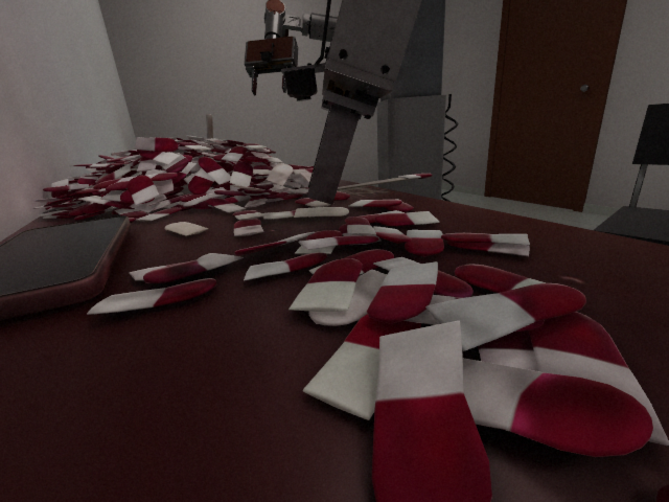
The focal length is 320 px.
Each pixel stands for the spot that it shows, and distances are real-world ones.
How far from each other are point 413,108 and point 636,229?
2.749 ft

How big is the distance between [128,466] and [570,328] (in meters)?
0.139

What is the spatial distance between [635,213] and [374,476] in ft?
5.017

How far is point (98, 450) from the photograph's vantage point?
0.087 meters

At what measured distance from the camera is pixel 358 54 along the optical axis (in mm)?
191

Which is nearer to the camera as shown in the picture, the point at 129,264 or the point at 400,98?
the point at 129,264

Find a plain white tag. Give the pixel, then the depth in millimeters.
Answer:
(319,210), 301 millimeters

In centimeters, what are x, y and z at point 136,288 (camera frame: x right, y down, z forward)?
(-11.2, 2.1, 18.3)

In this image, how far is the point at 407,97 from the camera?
74.7 cm

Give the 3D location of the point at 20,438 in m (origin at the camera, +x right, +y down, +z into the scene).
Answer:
(-0.090, 0.054, 0.092)

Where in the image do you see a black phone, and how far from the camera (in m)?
(59, 259), 0.198 m

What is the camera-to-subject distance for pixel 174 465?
8.1 cm

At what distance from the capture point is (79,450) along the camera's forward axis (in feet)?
0.286

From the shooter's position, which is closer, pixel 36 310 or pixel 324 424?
pixel 324 424

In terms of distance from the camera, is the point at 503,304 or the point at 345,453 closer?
the point at 345,453

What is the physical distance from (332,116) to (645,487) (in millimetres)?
242

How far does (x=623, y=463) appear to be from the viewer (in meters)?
0.074

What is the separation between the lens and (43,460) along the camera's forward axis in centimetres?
8.5

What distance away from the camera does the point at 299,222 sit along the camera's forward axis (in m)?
0.292
